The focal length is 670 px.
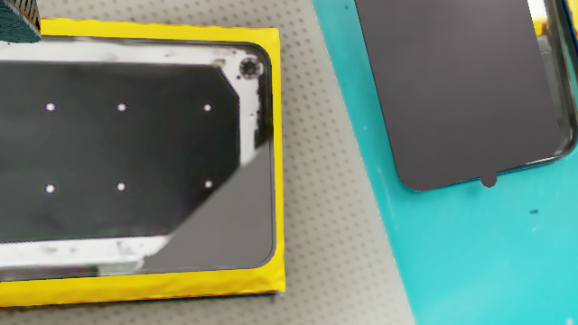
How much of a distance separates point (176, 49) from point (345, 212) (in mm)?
84

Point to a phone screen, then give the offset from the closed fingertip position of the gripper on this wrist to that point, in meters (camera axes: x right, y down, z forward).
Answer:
(447,82), offset (0.132, -0.042, 0.057)

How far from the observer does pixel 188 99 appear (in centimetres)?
22.3

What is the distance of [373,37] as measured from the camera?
0.247 metres

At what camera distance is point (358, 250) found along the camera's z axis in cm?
24.6

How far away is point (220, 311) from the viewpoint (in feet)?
0.763

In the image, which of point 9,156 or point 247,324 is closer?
point 9,156

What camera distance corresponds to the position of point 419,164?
0.816 feet

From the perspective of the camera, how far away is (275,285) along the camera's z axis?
0.233 m

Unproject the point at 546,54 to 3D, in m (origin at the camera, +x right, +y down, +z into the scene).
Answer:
(0.105, -0.044, 0.271)

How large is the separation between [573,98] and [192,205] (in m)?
0.158

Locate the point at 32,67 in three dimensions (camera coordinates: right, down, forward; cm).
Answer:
(-8.2, -3.0, 21.2)

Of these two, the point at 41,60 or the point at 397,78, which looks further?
the point at 397,78

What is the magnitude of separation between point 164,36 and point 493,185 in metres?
0.134

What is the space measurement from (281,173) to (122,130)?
0.186 ft

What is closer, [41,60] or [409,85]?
[41,60]

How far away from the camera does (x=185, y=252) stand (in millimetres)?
220

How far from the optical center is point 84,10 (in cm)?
22.7
